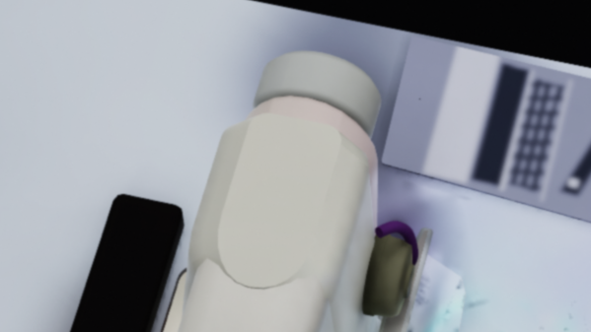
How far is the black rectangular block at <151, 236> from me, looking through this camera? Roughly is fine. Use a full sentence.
Looking through the camera, the black rectangular block at <151, 236> is about 7 ft away.
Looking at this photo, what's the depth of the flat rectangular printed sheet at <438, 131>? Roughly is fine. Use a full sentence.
The camera depth at the flat rectangular printed sheet at <438, 131> is 7 ft.
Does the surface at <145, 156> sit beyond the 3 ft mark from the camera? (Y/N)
Y
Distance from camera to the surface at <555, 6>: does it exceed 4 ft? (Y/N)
Y
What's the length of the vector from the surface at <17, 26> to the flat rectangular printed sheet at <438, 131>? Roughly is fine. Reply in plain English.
Straight-line distance, the surface at <17, 26> to the flat rectangular printed sheet at <438, 131>: 1 ft.
